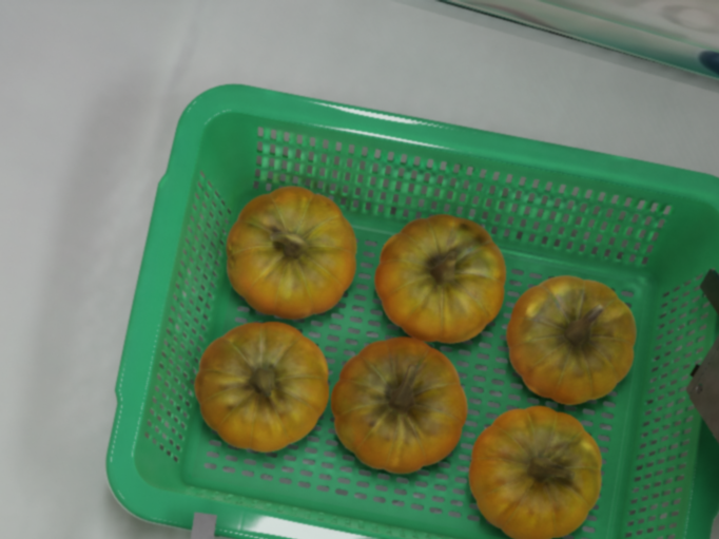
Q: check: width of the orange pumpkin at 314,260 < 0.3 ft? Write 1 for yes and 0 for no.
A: 1
